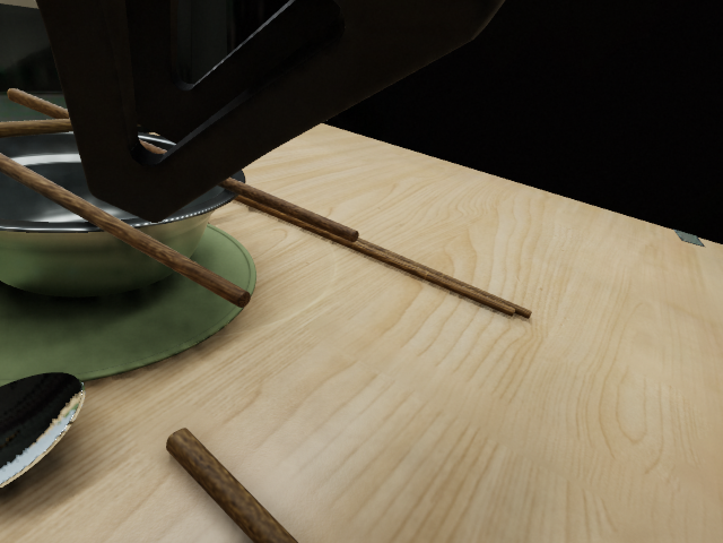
- What is the distance between the brown wooden chopstick at (x=212, y=285) and the spot at pixel (x=618, y=382), measured point to point, in cm?
- The distance is about 19.5 centimetres.
- Let me know the depth of the brown wooden chopstick at (x=212, y=285). Use cm.
- Estimated at 12.3 centimetres.
- Which is closer: the spot at pixel (x=275, y=34), the spot at pixel (x=35, y=316)?
- The spot at pixel (x=275, y=34) is nearer.
- What's the camera depth reading for the spot at pixel (x=717, y=190), in cm?
- It's about 112.4 centimetres away.
- Estimate how far the spot at pixel (x=717, y=190) lies from the spot at pixel (x=619, y=141) in the physical scene. Use cm.
- I get 26.7 centimetres.
